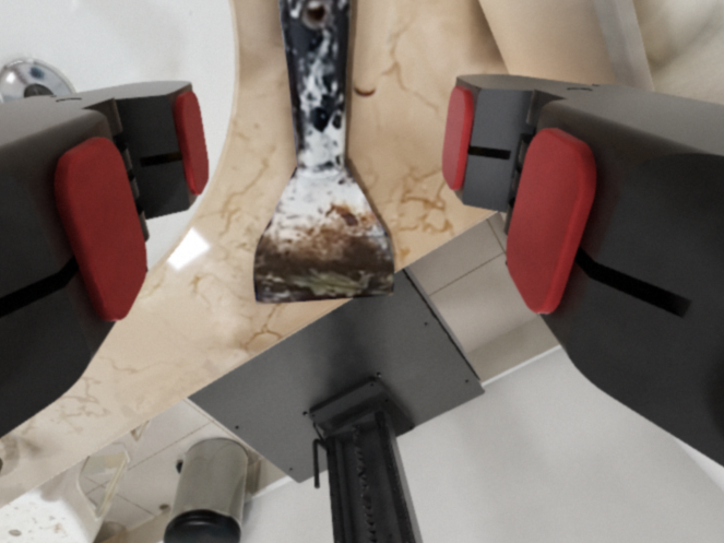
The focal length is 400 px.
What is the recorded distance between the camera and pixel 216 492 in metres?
1.330

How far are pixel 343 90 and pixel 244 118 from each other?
0.058 metres

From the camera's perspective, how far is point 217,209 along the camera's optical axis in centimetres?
23.5

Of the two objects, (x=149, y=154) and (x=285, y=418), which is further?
(x=285, y=418)

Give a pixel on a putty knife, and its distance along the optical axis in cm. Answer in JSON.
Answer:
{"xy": [312, 229], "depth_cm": 24.8}

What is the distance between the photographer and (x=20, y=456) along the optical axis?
1.047ft

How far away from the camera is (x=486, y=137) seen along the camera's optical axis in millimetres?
127

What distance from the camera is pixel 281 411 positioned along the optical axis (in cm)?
86.4

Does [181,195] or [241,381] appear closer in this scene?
[181,195]

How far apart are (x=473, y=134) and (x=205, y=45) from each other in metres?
0.234

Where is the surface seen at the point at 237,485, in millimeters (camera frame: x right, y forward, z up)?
(-451, 1407, -753)

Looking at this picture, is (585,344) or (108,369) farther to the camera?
(108,369)

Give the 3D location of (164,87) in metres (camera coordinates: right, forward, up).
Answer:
(-0.069, 0.127, 0.063)

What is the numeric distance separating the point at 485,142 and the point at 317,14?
0.110 m

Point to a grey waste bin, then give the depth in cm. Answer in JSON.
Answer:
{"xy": [214, 536], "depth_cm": 127.7}

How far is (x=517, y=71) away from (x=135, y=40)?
279mm

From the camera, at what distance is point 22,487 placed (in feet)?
1.115

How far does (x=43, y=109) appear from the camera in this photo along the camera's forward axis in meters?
0.080

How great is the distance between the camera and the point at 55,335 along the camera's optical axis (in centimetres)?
6.1
